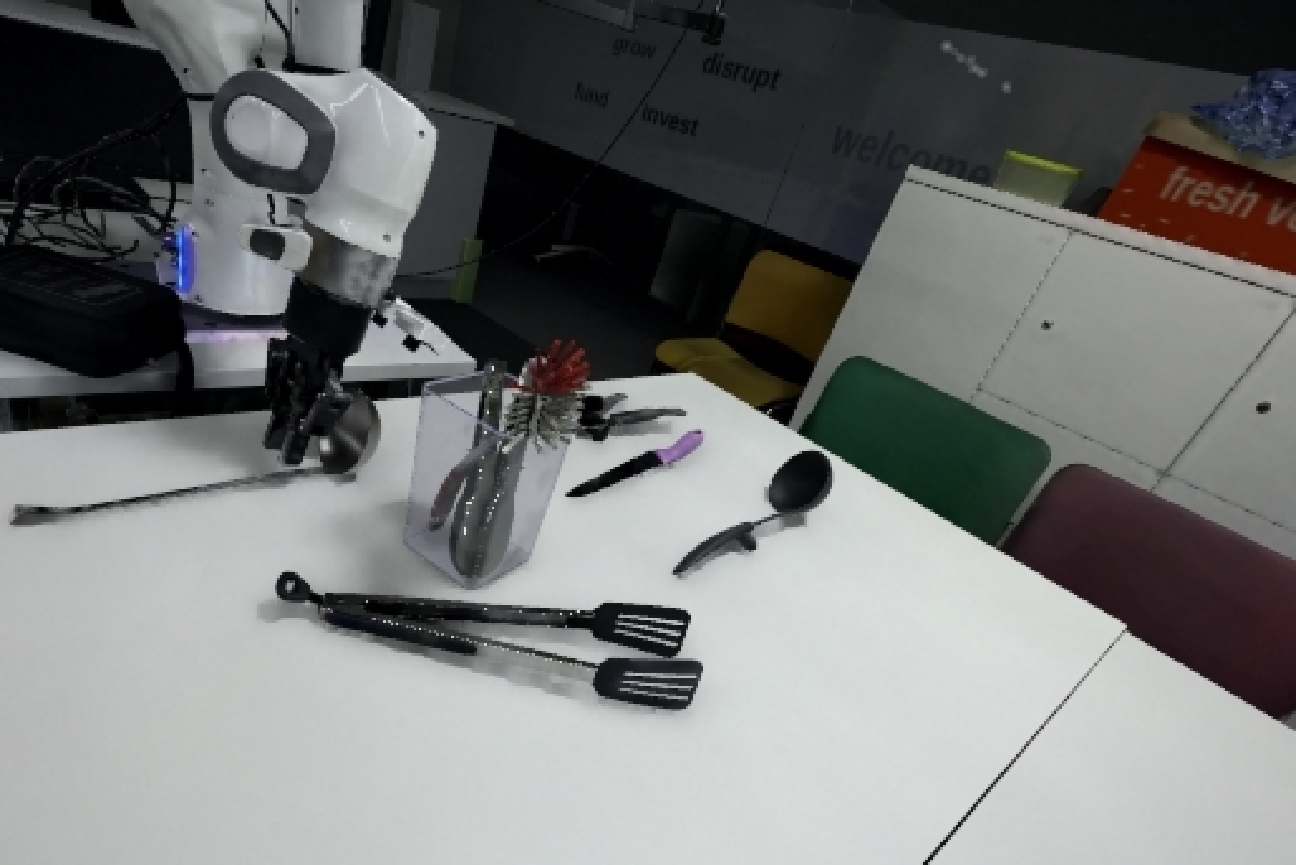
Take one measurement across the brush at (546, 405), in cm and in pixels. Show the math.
Actual span ≈ 8.1 cm
Edge pixels: (541, 453), (553, 343)
Span in pixels = √((553 - 541)² + (453 - 343)²) = 111 px
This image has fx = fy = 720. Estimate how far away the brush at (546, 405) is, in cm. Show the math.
Distance from the camera = focal length · actual span / span in pixels = 720 · 8.1 / 111 = 52.5 cm
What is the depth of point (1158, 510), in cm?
127.6
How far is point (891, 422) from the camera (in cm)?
161.4
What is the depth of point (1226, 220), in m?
1.47
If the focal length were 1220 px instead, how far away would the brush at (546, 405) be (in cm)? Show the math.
Distance from the camera = focal length · actual span / span in pixels = 1220 · 8.1 / 111 = 89.0 cm
